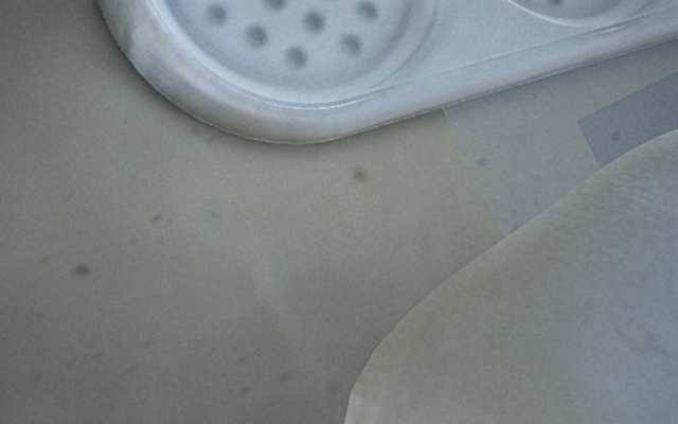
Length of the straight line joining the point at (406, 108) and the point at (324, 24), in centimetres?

Best guess: 3.3 cm.

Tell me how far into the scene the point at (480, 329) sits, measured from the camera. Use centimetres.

It's about 8.2 cm away.

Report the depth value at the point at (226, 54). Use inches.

Its depth is about 7.8 in.

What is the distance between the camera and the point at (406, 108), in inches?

8.3 in or so.

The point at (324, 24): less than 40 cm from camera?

yes

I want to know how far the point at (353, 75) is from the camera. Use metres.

It's 0.208 m away.

